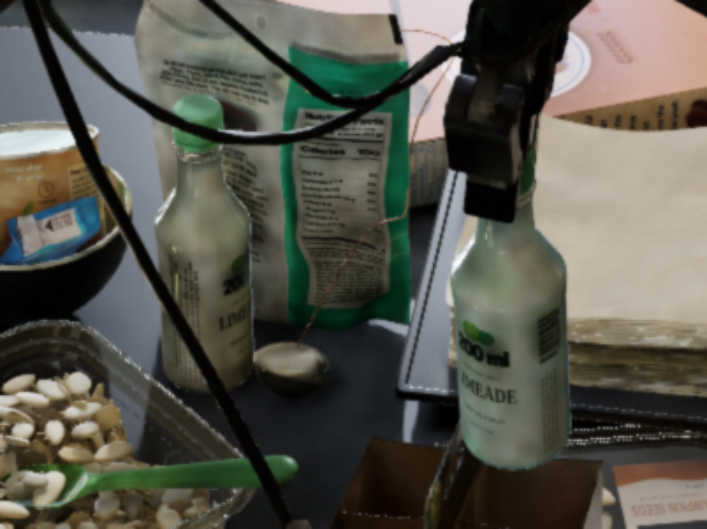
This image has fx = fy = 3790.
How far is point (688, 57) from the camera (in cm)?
217.7
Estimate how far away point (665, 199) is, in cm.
197.8
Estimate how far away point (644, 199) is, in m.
1.98
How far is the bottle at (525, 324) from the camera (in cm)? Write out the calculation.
Actual size ≈ 4.7 cm
Edge pixels: (455, 330), (567, 322)
Size in pixels = √((567 - 455)² + (330 - 322)²) = 112 px
Distance from the camera = focal length · actual size / size in pixels = 3790 · 4.7 / 112 = 159.0 cm
